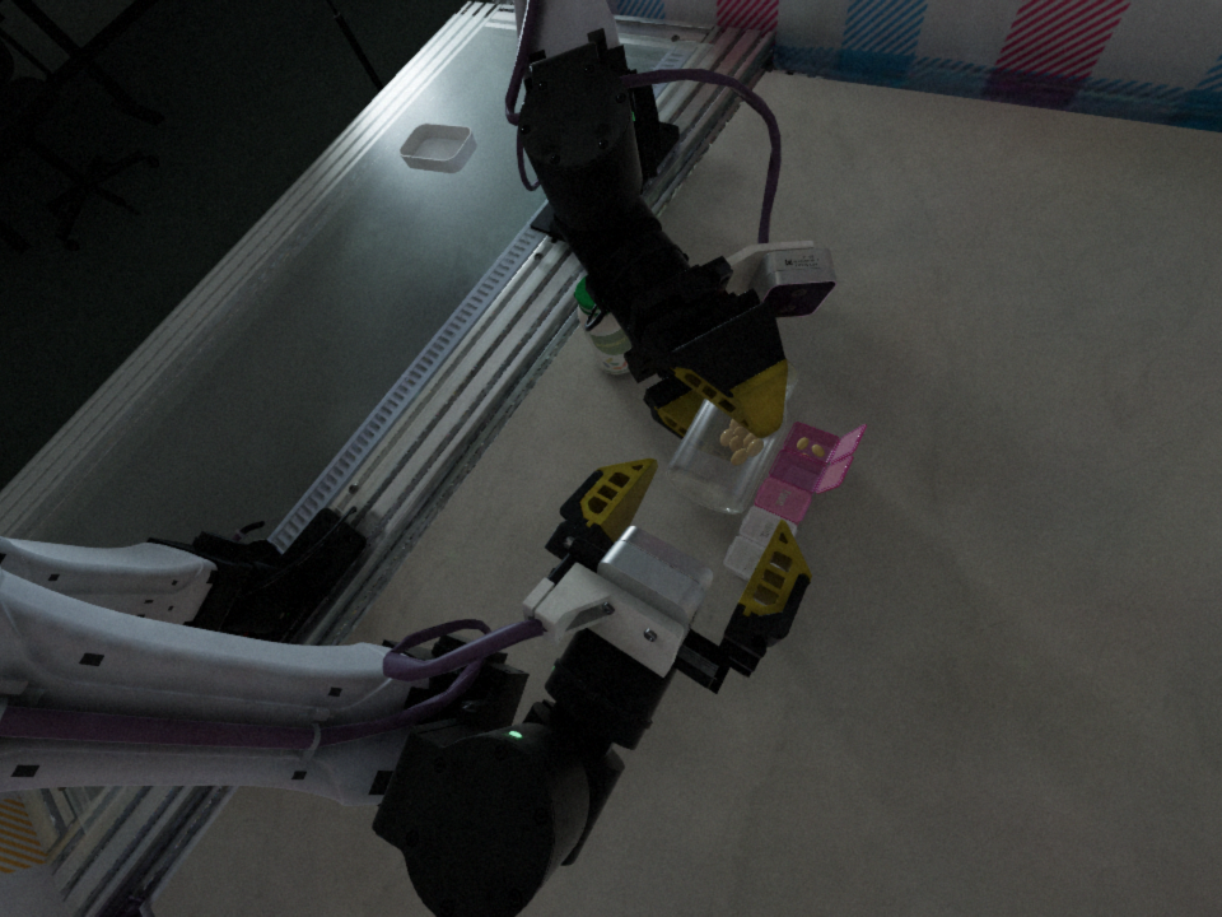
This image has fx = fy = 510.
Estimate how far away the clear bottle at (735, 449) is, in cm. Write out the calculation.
Physical size ≈ 4.9 cm
Endpoints: (690, 426), (767, 465)
Size in pixels = √((767 − 690)² + (465 − 426)²) = 86 px
Distance from the camera = focal length × physical size ÷ size in pixels = 510 × 4.9 ÷ 86 = 29.1 cm
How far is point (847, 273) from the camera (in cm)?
51.4
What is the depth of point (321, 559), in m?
0.527
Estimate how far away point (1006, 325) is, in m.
0.452
